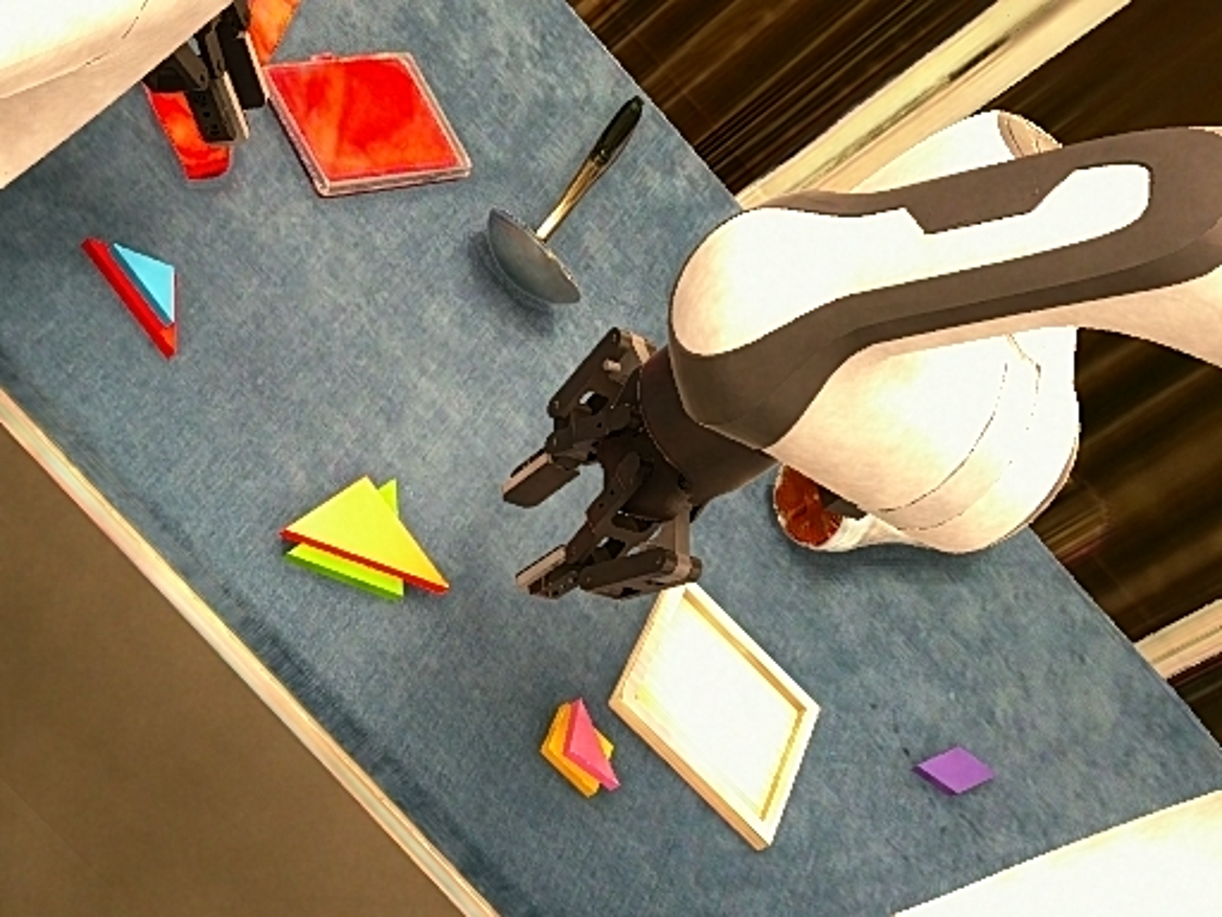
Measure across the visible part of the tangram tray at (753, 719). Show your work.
Real span ≈ 11.9 cm
Edge pixels: (642, 634), (792, 780)
Apparent span = √((792 - 642)² + (780 - 634)²) = 209 px
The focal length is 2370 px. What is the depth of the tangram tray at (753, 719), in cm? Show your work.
Distance = focal length × real span / apparent span = 2370 × 11.9 / 209 = 134.9 cm
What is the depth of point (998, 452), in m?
0.93
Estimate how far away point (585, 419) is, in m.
1.14
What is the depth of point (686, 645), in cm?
129.8
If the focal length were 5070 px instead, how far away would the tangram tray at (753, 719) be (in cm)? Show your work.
Distance = focal length × real span / apparent span = 5070 × 11.9 / 209 = 288.7 cm
